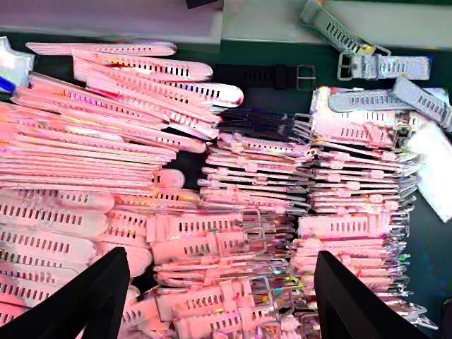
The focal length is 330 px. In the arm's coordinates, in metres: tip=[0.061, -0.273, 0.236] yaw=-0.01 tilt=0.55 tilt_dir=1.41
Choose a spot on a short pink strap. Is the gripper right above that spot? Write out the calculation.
Short pink strap: at (214, 240)
Where the gripper would land: (210, 206)
Offset right in the picture ≈ 0.003 m
Offset up in the picture ≈ -0.026 m
Picture right, in the arm's axes = (cos(yaw), sin(yaw)) = (cos(-0.01), sin(-0.01)) = (1.000, -0.010)
Picture up, in the arm's axes = (-sin(yaw), cos(yaw)) = (0.010, 1.000)
Move = offset right * picture right + offset up * picture up = 0.003 * (1.000, -0.010) + (-0.026) * (0.010, 1.000) = (0.003, -0.026) m
Goal = tip + move = (0.061, -0.273) + (0.003, -0.026) = (0.064, -0.299) m
Length of the move = sqrt(0.003^2 + (-0.026)^2) = 0.026 m
Lined up (within 0.02 m)? 0.026 >= 0.02, so no
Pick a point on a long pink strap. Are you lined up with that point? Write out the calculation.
Long pink strap: at (90, 227)
Where the gripper would land: (210, 206)
Offset right in the picture ≈ -0.098 m
Offset up in the picture ≈ -0.016 m
Picture right, in the arm's axes = (cos(yaw), sin(yaw)) = (cos(-0.01), sin(-0.01)) = (1.000, -0.010)
Picture up, in the arm's axes = (-sin(yaw), cos(yaw)) = (0.010, 1.000)
Move = offset right * picture right + offset up * picture up = -0.098 * (1.000, -0.010) + (-0.016) * (0.010, 1.000) = (-0.098, -0.015) m
Goal = tip + move = (0.061, -0.273) + (-0.098, -0.015) = (-0.037, -0.288) m
Length of the move = sqrt((-0.098)^2 + (-0.015)^2) = 0.099 m
Lined up (within 0.02 m)? 0.099 >= 0.02, so no
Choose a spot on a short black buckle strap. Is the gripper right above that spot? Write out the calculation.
Short black buckle strap: at (224, 73)
Where the gripper would land: (210, 206)
Offset right in the picture ≈ 0.011 m
Offset up in the picture ≈ 0.121 m
Picture right, in the arm's axes = (cos(yaw), sin(yaw)) = (cos(-0.01), sin(-0.01)) = (1.000, -0.010)
Picture up, in the arm's axes = (-sin(yaw), cos(yaw)) = (0.010, 1.000)
Move = offset right * picture right + offset up * picture up = 0.011 * (1.000, -0.010) + 0.121 * (0.010, 1.000) = (0.012, 0.121) m
Goal = tip + move = (0.061, -0.273) + (0.012, 0.121) = (0.073, -0.152) m
Length of the move = sqrt(0.012^2 + 0.121^2) = 0.122 m
Lined up (within 0.02 m)? 0.122 >= 0.02, so no
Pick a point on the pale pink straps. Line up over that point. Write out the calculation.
Pale pink straps: at (374, 123)
Where the gripper would land: (210, 206)
Offset right in the picture ≈ 0.151 m
Offset up in the picture ≈ 0.077 m
Picture right, in the arm's axes = (cos(yaw), sin(yaw)) = (cos(-0.01), sin(-0.01)) = (1.000, -0.010)
Picture up, in the arm's axes = (-sin(yaw), cos(yaw)) = (0.010, 1.000)
Move = offset right * picture right + offset up * picture up = 0.151 * (1.000, -0.010) + 0.077 * (0.010, 1.000) = (0.152, 0.075) m
Goal = tip + move = (0.061, -0.273) + (0.152, 0.075) = (0.213, -0.198) m
Length of the move = sqrt(0.152^2 + 0.075^2) = 0.169 m
Lined up already (within 0.02 m)? 0.169 >= 0.02, so no
